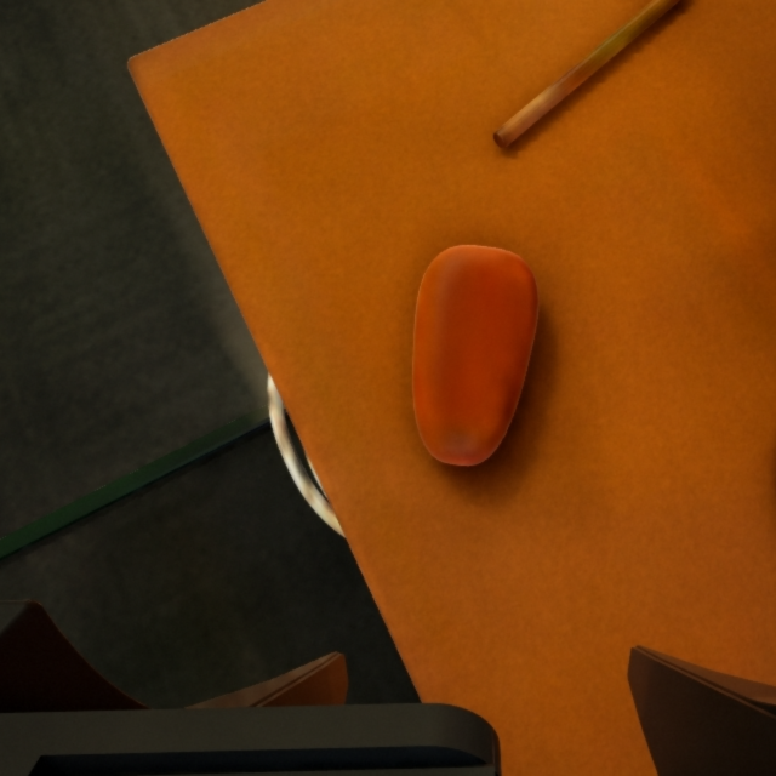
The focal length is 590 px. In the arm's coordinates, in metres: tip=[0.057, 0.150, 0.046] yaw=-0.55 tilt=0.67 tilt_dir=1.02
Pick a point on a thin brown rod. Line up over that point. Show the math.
Thin brown rod: pixel (646, 16)
Where the gripper would land: (483, 617)
Gap right in the image ~ 0.082 m
Gap up in the image ~ 0.261 m
Image right, in the arm's axes = (cos(yaw), sin(yaw)) = (cos(-0.55), sin(-0.55)) = (0.853, -0.523)
Image up, in the arm's axes = (-sin(yaw), cos(yaw)) = (0.523, 0.853)
Move = gap right * image right + gap up * image up = 0.082 * (0.853, -0.523) + 0.261 * (0.523, 0.853) = (0.206, 0.180) m
Target = tip + move = (0.057, 0.150) + (0.206, 0.180) = (0.263, 0.330) m
Distance to move = sqrt(0.206**2 + 0.180**2) = 0.274 m
Lined up before moving (within 0.02 m)? 0.274 >= 0.02, so no
